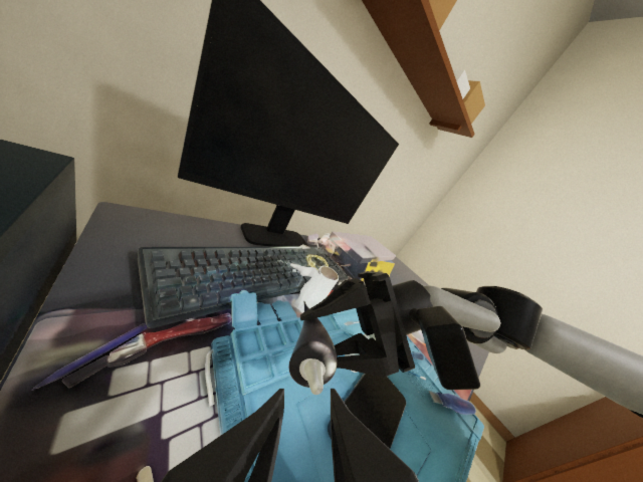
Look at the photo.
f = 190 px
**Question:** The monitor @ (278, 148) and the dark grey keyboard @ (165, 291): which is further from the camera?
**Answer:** The monitor.

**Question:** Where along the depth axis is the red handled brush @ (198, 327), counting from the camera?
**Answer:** About 0.264m.

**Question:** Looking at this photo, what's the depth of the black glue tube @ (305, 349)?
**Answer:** About 0.147m.

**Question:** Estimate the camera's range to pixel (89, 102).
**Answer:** About 0.482m.

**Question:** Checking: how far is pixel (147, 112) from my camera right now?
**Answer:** About 0.541m.

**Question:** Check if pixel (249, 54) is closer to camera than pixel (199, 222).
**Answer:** Yep.

